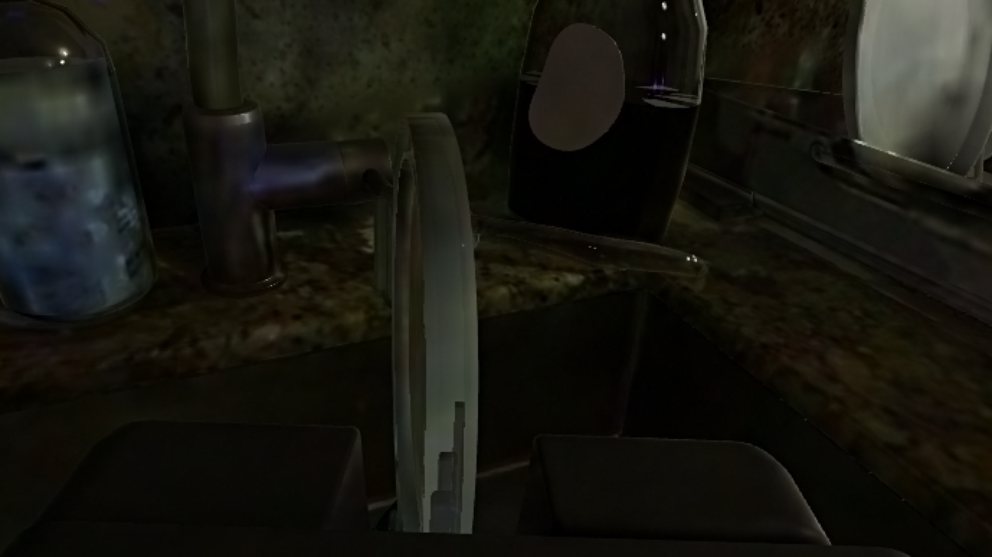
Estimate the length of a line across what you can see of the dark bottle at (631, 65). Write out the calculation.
Real size ~ 11.7 cm
Endpoints: (524, 51), (703, 76)
Apparent size = sqrt((703 - 524)**2 + (76 - 51)**2) = 181 px
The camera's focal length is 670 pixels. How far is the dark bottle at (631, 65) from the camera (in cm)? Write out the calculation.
Distance from the camera = focal length * real size / apparent size = 670 * 11.7 / 181 = 43.3 cm
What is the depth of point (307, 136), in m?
0.480
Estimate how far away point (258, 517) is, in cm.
4.4
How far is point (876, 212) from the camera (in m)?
0.404
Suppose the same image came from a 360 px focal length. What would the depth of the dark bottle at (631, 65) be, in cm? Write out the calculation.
Distance from the camera = focal length * real size / apparent size = 360 * 11.7 / 181 = 23.3 cm
